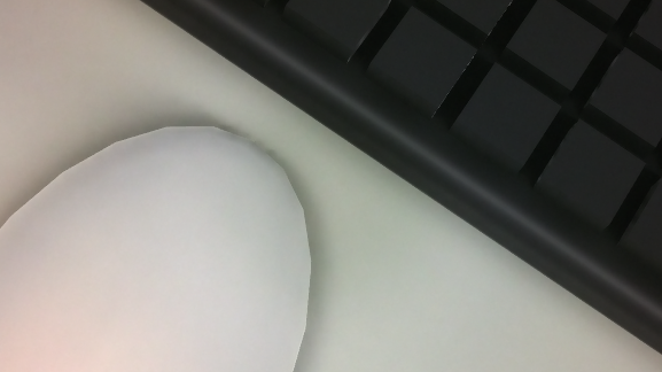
- What distance is pixel (587, 108) from the camera at?
- Approximately 27.5 cm.
- What's the front-to-back distance from pixel (207, 209) to pixel (113, 16), relative to the camera?
- Approximately 4.0 cm.
- Give me the direct distance from pixel (496, 25) to pixel (587, 108).
- Approximately 2.5 cm.
- Is pixel (496, 25) at less than 20 cm from the camera?
- No.
- How far off is pixel (139, 64) from whoever took this picture?
- Approximately 28.1 cm.
- Work out how far pixel (399, 234) is from the camera's viewpoint.
- Approximately 27.9 cm.
- How far back from the lens is pixel (291, 341)?
- Approximately 25.1 cm.
